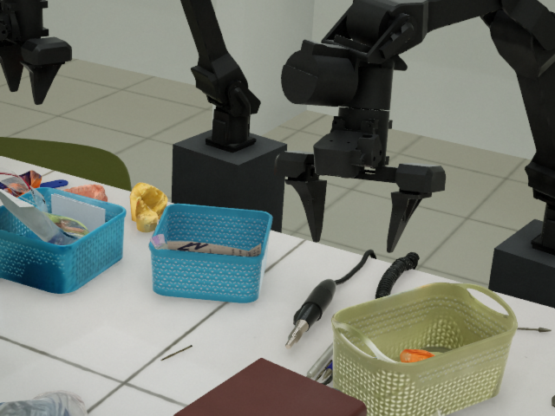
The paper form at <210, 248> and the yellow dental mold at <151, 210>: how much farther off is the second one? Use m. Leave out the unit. 0.22
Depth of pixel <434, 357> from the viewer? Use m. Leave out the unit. 1.13
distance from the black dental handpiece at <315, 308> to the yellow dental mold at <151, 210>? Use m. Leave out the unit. 0.34
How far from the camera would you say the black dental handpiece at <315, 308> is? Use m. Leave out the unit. 1.34
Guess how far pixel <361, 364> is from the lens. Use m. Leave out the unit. 1.15
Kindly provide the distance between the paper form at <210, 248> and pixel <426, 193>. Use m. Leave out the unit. 0.28
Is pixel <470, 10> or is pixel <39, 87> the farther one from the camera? pixel <39, 87>
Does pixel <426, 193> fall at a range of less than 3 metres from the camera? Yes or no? Yes
